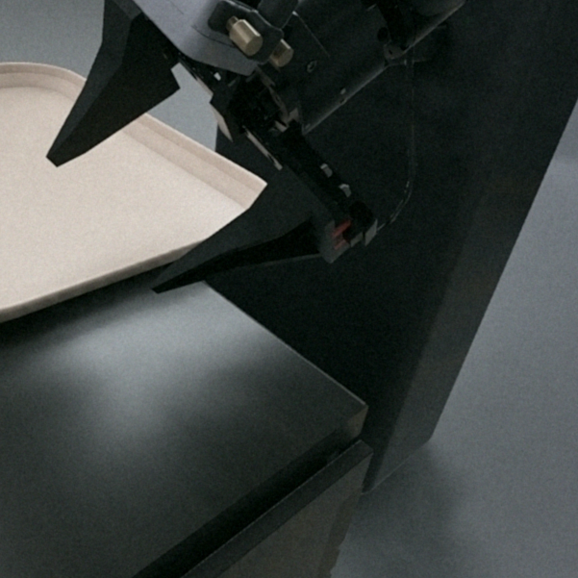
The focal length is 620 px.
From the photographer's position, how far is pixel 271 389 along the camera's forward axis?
11.45 inches

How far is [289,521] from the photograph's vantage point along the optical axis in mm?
260

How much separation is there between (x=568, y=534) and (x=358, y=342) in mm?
729

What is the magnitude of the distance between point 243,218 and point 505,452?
1.466 metres

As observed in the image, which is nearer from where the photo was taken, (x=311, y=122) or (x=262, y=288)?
(x=311, y=122)

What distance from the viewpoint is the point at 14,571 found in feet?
0.659

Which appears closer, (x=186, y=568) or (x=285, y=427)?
(x=186, y=568)

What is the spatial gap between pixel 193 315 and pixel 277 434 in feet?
0.293

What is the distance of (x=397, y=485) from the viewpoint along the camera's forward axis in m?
1.406

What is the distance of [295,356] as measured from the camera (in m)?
0.314

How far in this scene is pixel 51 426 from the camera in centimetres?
25.2

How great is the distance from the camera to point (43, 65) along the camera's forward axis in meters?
0.563

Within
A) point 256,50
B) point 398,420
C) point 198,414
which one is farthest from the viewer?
point 398,420

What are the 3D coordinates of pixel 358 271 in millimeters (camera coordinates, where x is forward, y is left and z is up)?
(1027, -115, 28)

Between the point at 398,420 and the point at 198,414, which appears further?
the point at 398,420

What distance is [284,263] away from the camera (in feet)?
3.771

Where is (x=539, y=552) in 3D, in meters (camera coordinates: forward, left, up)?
(1.319, -0.532, -0.562)

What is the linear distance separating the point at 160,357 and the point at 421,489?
124.4 cm

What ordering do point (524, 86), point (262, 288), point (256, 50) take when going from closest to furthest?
point (256, 50)
point (524, 86)
point (262, 288)

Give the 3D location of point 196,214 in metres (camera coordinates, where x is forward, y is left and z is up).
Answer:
(0.412, 0.062, 0.049)

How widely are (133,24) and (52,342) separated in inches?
5.97

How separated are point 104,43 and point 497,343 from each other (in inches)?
71.19

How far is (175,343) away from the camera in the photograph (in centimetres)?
30.7
